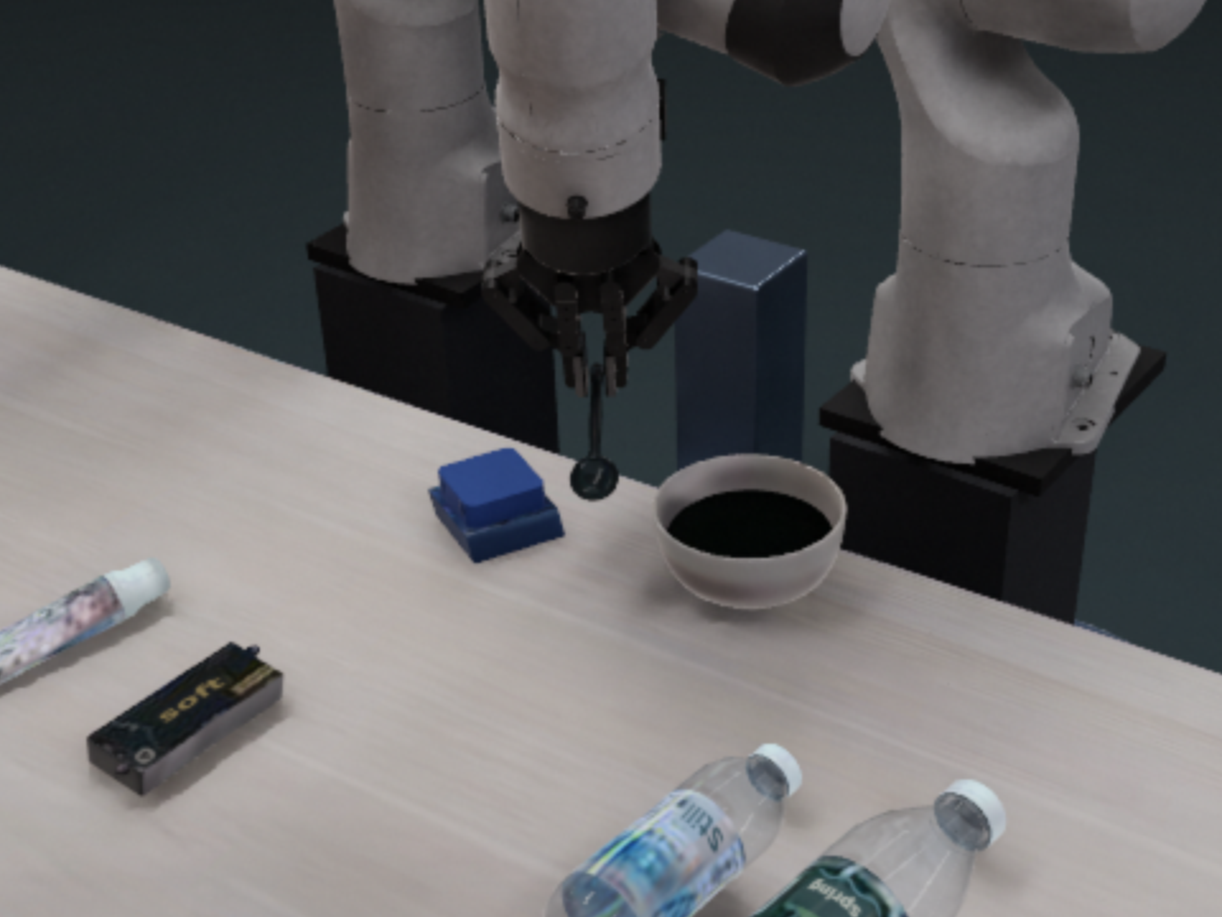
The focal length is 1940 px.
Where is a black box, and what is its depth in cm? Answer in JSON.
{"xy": [166, 742], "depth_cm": 108.8}
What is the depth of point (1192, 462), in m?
2.59
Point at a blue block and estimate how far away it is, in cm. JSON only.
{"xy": [479, 505], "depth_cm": 124.2}
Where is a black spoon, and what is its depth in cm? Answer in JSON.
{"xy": [602, 475], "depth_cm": 116.9}
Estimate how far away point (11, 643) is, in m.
1.18
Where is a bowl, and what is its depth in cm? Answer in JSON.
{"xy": [729, 554], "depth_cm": 119.1}
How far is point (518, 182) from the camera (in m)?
1.05
